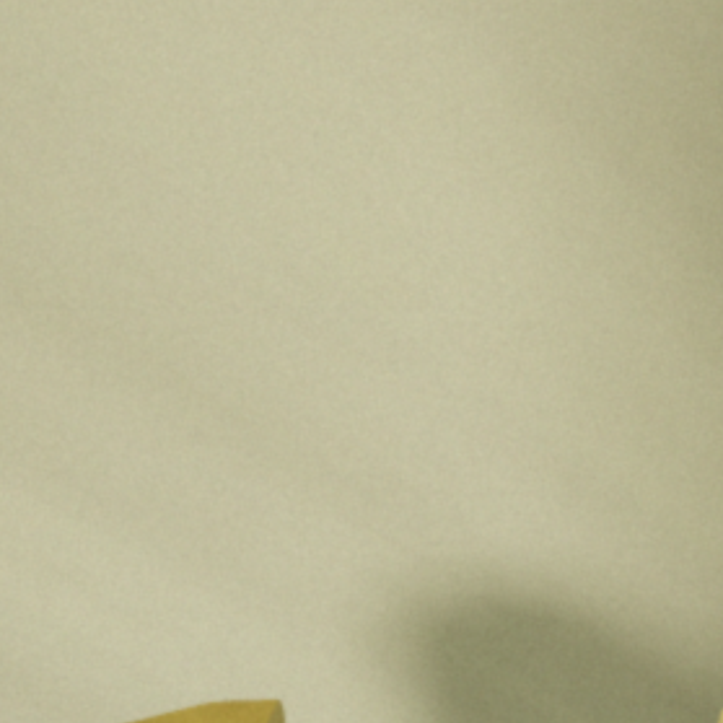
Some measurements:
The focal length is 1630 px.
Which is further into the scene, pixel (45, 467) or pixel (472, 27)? Measured from the camera, the farther of pixel (45, 467) and pixel (472, 27) is pixel (45, 467).
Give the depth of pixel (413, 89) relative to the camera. Looking through the camera, pixel (413, 89) is about 15.9 cm away.
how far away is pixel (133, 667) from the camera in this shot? From the viewpoint of this photo, pixel (133, 667) is 23.4 cm away.
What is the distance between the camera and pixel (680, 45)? Pixel (680, 45) sits 15.1 cm from the camera.
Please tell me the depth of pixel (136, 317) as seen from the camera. Pixel (136, 317) sits 18.5 cm from the camera.
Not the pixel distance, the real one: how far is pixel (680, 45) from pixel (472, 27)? A string stretched from pixel (680, 45) to pixel (472, 27) would measure 1.9 cm.
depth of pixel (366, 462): The photo places pixel (366, 462) at a depth of 19.7 cm.
